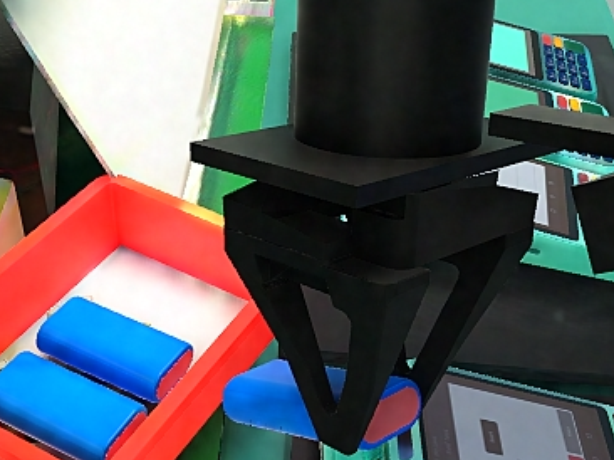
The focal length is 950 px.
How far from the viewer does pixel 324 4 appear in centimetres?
26.4

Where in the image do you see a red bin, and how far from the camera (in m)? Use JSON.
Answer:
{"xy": [94, 227], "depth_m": 0.504}

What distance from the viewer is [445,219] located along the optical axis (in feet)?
0.89

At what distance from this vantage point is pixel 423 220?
0.861ft

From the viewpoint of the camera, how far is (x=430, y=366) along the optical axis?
0.33m

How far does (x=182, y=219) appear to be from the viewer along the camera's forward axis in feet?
1.62

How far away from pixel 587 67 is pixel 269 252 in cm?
47.0

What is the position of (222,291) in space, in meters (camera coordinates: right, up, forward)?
(-0.045, -0.033, 0.502)

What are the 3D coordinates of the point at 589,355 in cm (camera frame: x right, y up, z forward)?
(15.3, -6.8, 51.7)

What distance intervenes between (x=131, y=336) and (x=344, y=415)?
6.92 inches

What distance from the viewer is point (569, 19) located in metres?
0.83

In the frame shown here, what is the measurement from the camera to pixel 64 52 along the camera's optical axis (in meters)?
0.48

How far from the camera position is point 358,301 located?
261mm

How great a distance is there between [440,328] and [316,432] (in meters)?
0.05

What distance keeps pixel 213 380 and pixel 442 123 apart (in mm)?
213

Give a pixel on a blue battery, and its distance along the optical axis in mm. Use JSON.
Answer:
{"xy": [156, 353], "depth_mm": 437}
